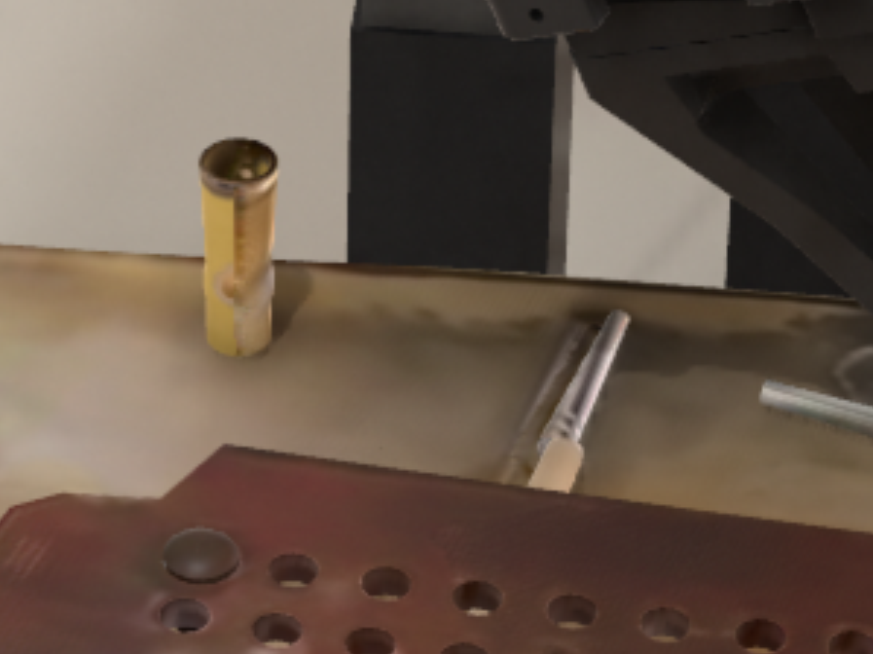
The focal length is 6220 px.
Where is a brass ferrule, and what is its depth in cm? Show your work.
Location: (235, 287)
Edges: (237, 137), (237, 356)
Apparent span = 356 - 137 = 219 px
Real span ≈ 3.9 cm
Distance = focal length × real span / apparent span = 6220 × 3.9 / 219 = 110.8 cm
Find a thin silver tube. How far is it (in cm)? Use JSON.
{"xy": [801, 404], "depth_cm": 104.1}
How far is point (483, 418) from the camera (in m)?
1.05
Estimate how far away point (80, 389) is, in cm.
105.4
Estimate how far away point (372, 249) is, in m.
1.55
